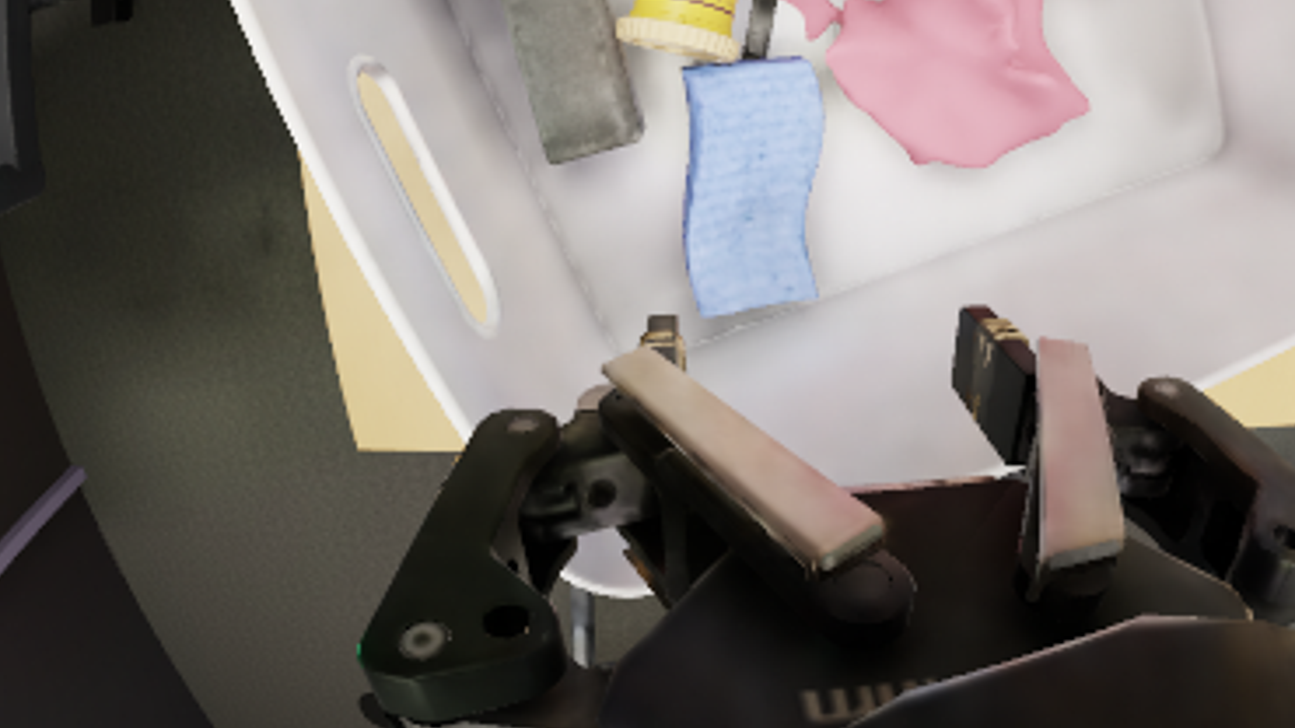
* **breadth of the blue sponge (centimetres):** 5.5
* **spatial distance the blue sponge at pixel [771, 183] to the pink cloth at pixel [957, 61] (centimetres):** 9.8
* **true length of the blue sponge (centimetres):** 11.1
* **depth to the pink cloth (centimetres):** 28.0
